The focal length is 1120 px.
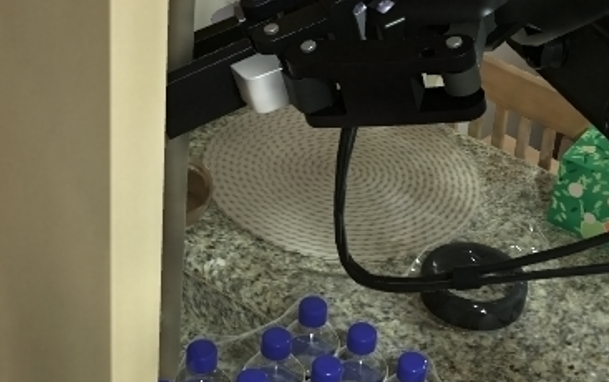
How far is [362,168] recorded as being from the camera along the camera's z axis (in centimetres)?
151.3

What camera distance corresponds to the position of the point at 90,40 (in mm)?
311

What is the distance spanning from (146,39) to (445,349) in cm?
97.5

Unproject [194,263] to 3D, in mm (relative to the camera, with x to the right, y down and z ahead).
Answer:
(-129, 85, 1345)

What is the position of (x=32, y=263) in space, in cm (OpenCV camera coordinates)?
(-9.3, 2.4, 39.3)

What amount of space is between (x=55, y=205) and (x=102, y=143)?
0.151 feet

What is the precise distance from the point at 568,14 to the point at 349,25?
7.6 cm

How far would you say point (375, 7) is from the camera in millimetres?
369

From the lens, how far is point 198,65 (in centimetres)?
36.8

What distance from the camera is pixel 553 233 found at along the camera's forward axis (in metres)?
1.435

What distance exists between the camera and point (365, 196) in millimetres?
1460

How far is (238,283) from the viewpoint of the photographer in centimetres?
131.5

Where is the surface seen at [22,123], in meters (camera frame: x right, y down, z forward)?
(-0.089, -0.022, 0.362)

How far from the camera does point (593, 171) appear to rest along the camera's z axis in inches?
54.20

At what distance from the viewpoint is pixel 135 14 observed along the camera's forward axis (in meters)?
0.304

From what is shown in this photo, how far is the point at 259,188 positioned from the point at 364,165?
0.515ft
